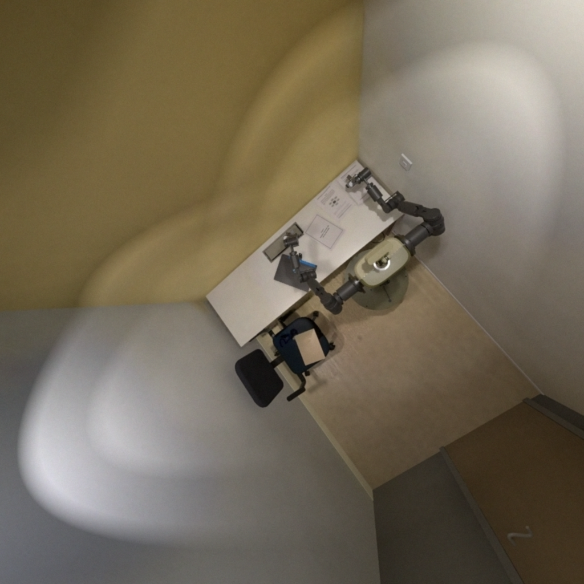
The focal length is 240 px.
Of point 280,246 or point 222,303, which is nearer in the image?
point 280,246

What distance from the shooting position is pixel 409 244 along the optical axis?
4.534 feet

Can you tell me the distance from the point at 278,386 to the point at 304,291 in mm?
874

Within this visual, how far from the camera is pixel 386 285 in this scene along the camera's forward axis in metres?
2.263

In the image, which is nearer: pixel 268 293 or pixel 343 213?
pixel 343 213

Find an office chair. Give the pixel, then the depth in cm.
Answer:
[247,370], 196.1 cm

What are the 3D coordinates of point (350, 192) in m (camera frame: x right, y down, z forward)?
(0.484, -0.824, 1.990)

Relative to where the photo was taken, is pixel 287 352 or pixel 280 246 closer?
pixel 280 246

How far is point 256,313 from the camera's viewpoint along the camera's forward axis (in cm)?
220.0

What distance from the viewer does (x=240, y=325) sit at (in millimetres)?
2241

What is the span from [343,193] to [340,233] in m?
0.339

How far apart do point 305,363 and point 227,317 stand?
2.828 ft

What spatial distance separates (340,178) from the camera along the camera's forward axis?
2.013 meters

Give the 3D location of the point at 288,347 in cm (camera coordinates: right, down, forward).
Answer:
(-3.6, 53.8, 234.8)

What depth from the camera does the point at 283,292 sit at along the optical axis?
7.017 ft

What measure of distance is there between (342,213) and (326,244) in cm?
28.5

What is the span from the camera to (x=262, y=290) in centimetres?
218.9

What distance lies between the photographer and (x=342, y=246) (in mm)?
2012

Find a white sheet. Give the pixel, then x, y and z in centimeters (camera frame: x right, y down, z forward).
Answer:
[331,201], at (33.1, -77.2, 203.8)
